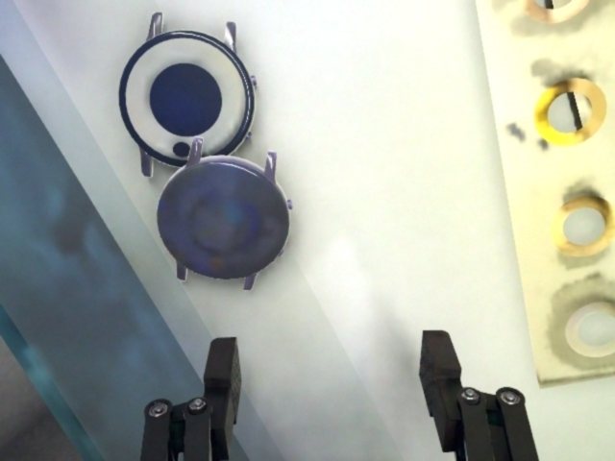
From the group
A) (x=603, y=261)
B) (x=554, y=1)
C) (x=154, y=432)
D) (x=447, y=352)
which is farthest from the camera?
(x=603, y=261)

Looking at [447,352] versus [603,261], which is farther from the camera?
[603,261]

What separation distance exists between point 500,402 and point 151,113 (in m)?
0.146

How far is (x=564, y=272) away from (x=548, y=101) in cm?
6.7

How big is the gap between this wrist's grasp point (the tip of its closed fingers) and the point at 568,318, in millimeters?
111

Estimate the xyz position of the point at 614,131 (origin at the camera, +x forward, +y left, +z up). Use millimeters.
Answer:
(206, -114, 37)

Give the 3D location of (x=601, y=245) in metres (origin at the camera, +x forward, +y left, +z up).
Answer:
(0.217, -0.115, -0.006)

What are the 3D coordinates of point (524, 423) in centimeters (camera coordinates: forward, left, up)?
(13.9, -5.4, -4.8)

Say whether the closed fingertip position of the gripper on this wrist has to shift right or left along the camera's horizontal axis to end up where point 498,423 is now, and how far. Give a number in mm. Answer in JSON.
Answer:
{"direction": "right", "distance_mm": 44}

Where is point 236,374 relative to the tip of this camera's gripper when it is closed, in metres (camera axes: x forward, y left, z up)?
(-0.004, 0.029, -0.002)

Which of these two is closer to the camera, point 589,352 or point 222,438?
point 222,438

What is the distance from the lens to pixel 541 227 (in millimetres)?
216

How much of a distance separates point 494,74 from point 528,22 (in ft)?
0.068

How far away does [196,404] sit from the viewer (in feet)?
0.484

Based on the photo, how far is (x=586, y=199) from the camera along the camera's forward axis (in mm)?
213

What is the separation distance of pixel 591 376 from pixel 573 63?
0.126m

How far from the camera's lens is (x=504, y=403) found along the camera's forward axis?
0.145 meters

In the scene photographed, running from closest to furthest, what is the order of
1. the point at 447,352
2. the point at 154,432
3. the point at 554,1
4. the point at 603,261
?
the point at 154,432 < the point at 447,352 < the point at 554,1 < the point at 603,261

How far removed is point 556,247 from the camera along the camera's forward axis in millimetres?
218

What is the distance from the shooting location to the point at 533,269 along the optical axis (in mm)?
221

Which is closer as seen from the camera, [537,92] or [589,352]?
[537,92]

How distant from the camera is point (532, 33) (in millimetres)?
200

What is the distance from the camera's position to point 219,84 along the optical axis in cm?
19.6

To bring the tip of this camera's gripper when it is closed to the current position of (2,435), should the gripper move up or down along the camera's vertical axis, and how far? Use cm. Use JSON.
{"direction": "down", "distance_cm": 12.9}

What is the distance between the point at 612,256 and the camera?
0.218 m

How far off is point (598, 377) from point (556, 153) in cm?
9.6
